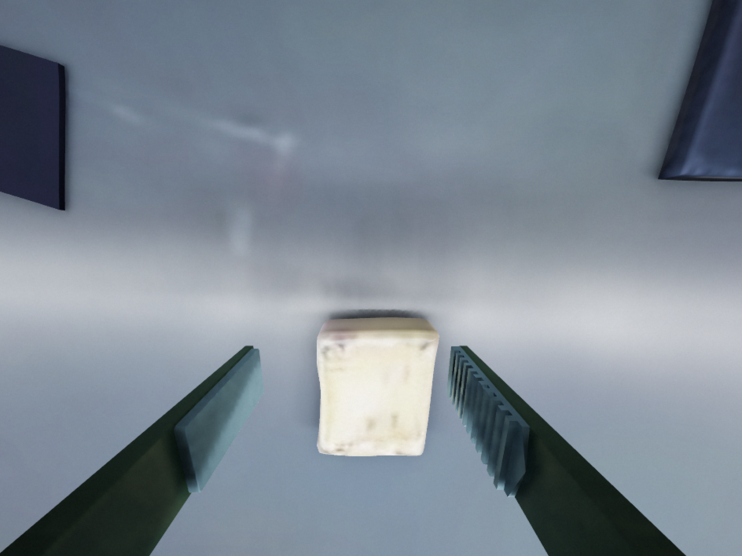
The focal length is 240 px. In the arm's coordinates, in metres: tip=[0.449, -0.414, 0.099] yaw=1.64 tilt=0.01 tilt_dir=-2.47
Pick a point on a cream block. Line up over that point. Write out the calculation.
Cream block: pixel (365, 413)
Spot straight below the gripper: (358, 339)
Gap right in the image ≈ 0.004 m
Gap up in the image ≈ -0.053 m
Image right, in the arm's axes = (cos(yaw), sin(yaw)) = (cos(1.64), sin(1.64)) = (-0.069, 0.998)
Image up, in the arm's axes = (-sin(yaw), cos(yaw)) = (-0.998, -0.069)
Move = gap right · image right + gap up · image up = 0.004 · (-0.069, 0.998) + (-0.053) · (-0.998, -0.069) = (0.053, 0.008) m
Target = tip + move = (0.449, -0.414) + (0.053, 0.008) = (0.502, -0.406) m
Distance to move = √(0.053² + 0.008²) = 0.054 m
Lined up before the move (within 0.02 m)? 0.054 ≥ 0.02, so no
